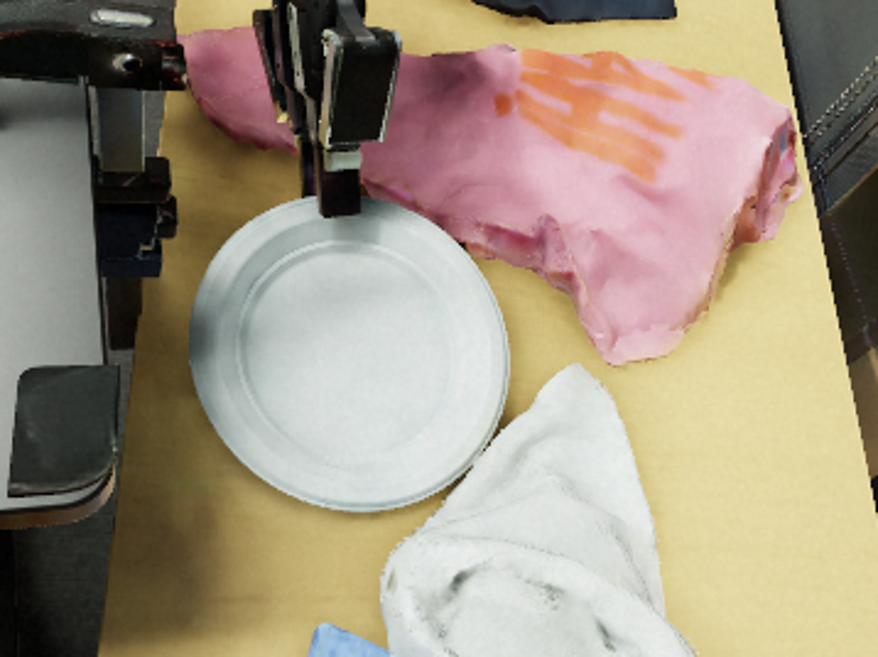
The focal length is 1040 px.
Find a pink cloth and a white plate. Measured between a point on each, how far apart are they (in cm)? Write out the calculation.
Pink cloth: at (717, 158), depth ≈ 67.9 cm
White plate: at (310, 310), depth ≈ 56.3 cm
Difference in the image plane ≈ 25.9 cm
Depth difference = 67.9 − 56.3 = 11.6 cm
Straight-line distance = √(difference in the image plane² + depth difference²) = √(25.9² + 11.6²) = 28.4 cm
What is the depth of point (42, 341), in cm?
35.0
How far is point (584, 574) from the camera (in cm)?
49.5
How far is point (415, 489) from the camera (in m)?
0.553
